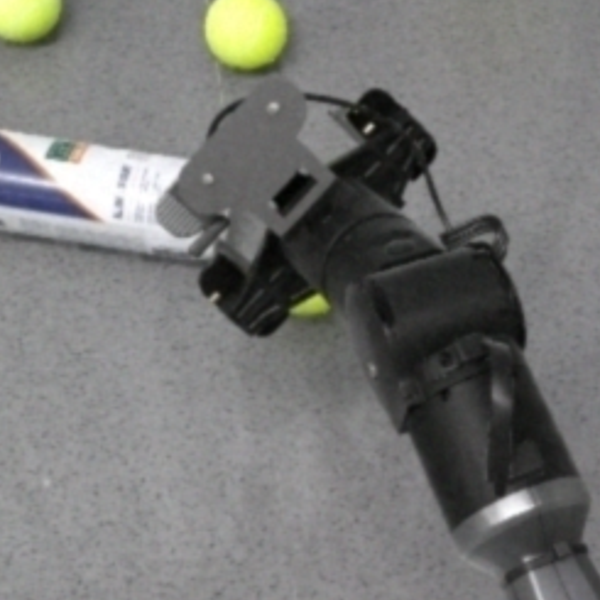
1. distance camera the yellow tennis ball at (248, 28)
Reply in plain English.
In camera coordinates, the yellow tennis ball at (248, 28) has a depth of 37.7 inches.
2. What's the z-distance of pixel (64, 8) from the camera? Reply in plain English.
Looking through the camera, pixel (64, 8) is about 41.2 inches away.
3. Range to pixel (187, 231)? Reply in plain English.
The scene depth at pixel (187, 231) is 22.2 inches.
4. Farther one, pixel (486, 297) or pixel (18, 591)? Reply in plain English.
Of pixel (486, 297) and pixel (18, 591), the one sitting further away is pixel (18, 591).
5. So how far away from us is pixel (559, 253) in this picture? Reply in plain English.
The camera is separated from pixel (559, 253) by 36.3 inches.
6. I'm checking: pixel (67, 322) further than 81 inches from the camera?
Nope
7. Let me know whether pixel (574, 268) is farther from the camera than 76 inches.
Nope
